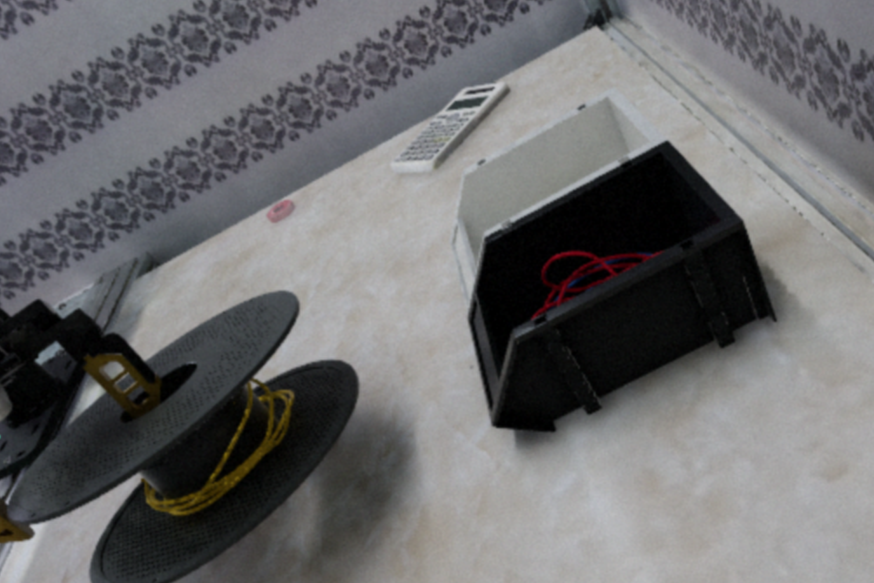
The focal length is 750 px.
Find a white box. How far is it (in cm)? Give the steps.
Pixel: (495, 192)
Edge pixels: (452, 252), (628, 99)
Apparent size = sqrt((628 - 452)^2 + (252 - 99)^2) = 233 px
True size: about 18.4 cm
Depth = focal length * true size / apparent size = 750 * 18.4 / 233 = 59.2 cm
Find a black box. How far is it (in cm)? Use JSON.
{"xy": [580, 369], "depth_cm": 44.9}
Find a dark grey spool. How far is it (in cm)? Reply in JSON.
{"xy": [244, 345], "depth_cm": 44.9}
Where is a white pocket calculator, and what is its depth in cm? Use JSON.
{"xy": [453, 127], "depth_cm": 86.9}
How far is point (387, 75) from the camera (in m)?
1.009
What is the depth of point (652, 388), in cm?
45.6
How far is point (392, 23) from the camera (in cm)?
97.3
